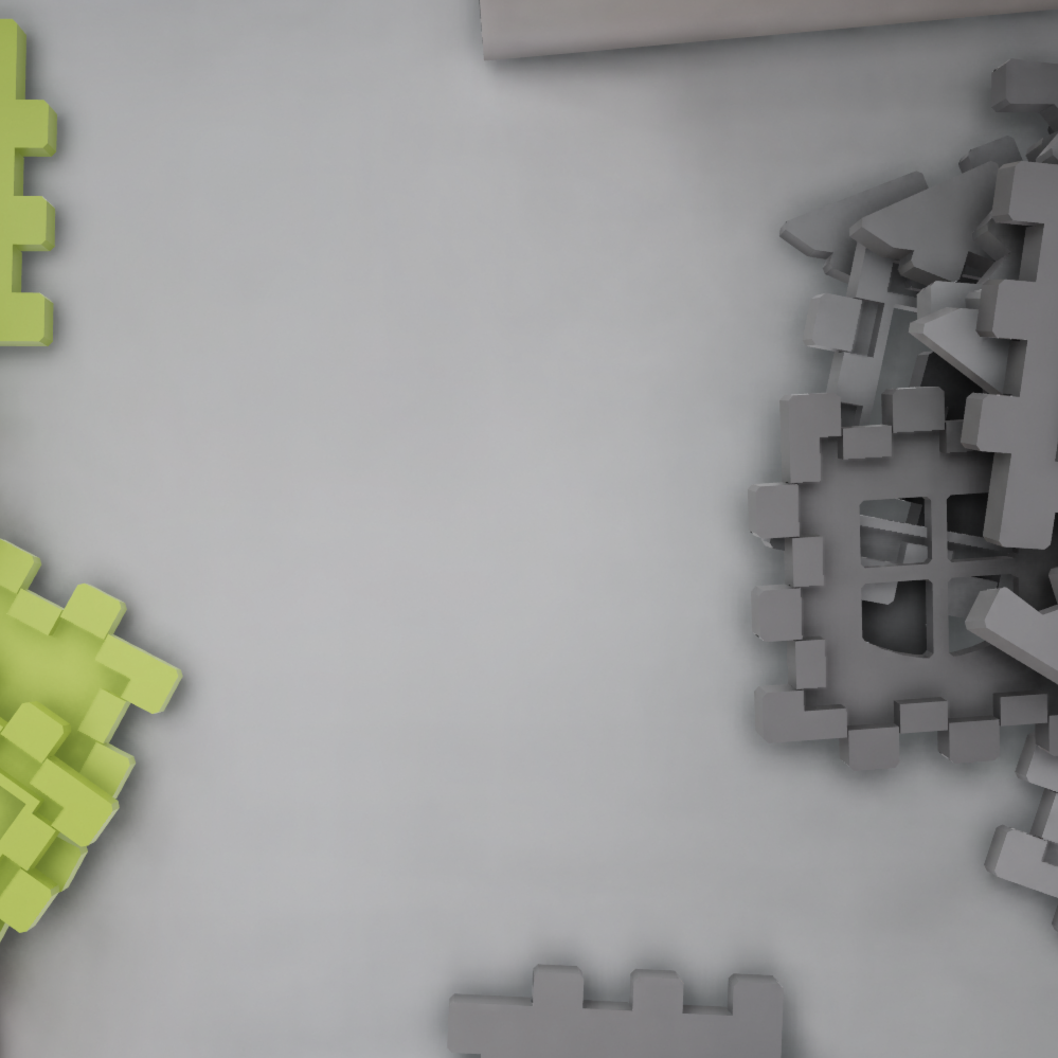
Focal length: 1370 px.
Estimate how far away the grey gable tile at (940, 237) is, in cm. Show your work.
Physical size: about 1.3 cm
Opposite edges: (920, 192), (958, 279)
Apparent size = sqrt((958 - 920)^2 + (279 - 192)^2) = 95 px
Depth = focal length * physical size / apparent size = 1370 * 1.3 / 95 = 18.7 cm
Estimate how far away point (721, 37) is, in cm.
20.6
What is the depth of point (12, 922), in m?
0.192
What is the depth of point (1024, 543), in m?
0.178
